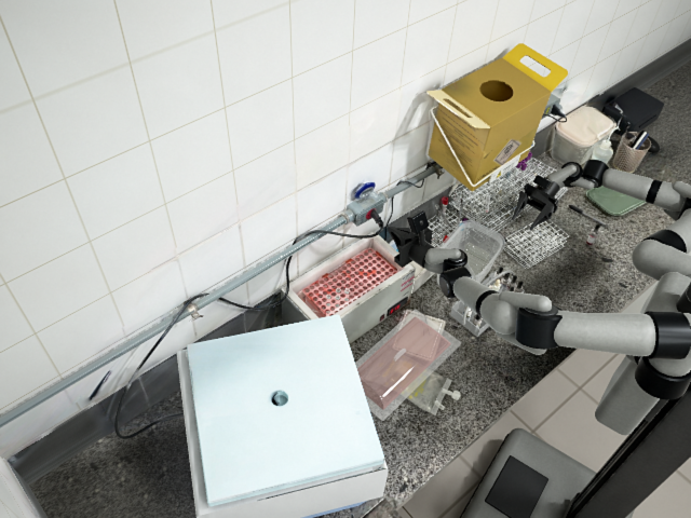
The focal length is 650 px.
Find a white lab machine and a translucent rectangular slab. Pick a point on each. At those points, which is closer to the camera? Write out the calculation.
White lab machine: pixel (303, 427), depth ≈ 129.9 cm
Translucent rectangular slab: pixel (380, 379), depth ≈ 168.5 cm
Comparison: 129.9 < 168.5
Closer: white lab machine
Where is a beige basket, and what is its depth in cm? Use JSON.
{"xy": [622, 162], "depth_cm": 227.7}
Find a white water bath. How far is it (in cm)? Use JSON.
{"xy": [354, 313], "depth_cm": 170.1}
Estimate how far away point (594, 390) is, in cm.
272.0
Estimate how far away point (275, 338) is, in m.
1.433
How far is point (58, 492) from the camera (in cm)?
151.9
